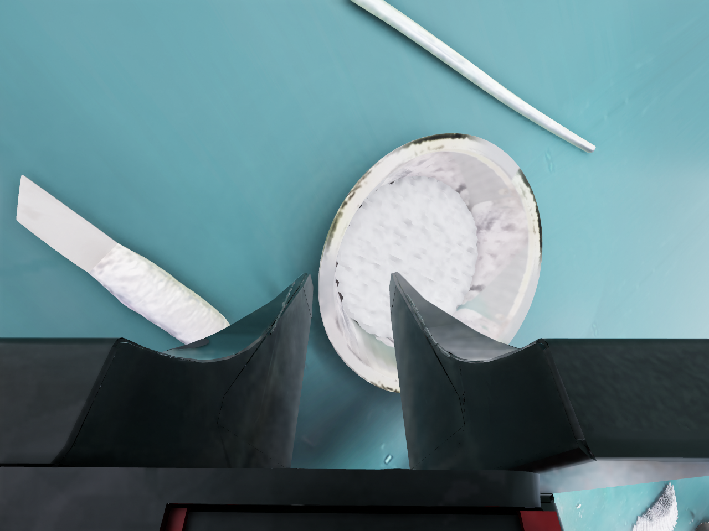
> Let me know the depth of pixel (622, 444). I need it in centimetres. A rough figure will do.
3 cm.
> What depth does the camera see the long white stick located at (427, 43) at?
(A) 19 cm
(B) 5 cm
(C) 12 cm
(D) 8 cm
(A) 19 cm
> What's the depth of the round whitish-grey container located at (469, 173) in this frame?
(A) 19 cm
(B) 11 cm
(A) 19 cm
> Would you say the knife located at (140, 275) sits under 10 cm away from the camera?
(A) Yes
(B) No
(B) No
